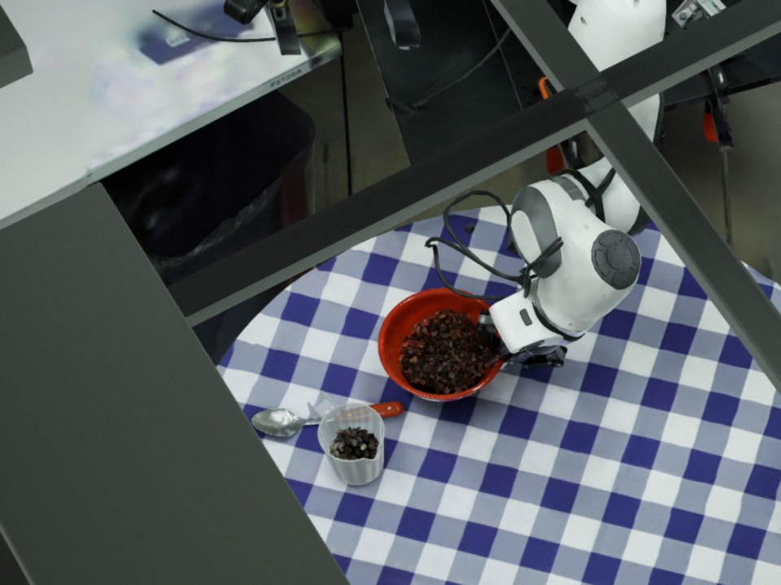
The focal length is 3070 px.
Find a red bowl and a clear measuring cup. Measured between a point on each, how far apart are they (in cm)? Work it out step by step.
Red bowl: at (397, 328), depth: about 392.3 cm
Clear measuring cup: at (344, 469), depth: about 382.4 cm
Difference across the image: about 18.5 cm
Depth difference = 392.3 - 382.4 = 9.9 cm
Distance = sqrt(difference across the image^2 + depth difference^2) = sqrt(18.5^2 + 9.9^2) = 21.0 cm
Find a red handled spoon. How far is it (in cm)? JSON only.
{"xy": [264, 419], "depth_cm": 391.2}
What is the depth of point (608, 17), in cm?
342.2
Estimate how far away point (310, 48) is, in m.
4.230
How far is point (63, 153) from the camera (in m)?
4.150
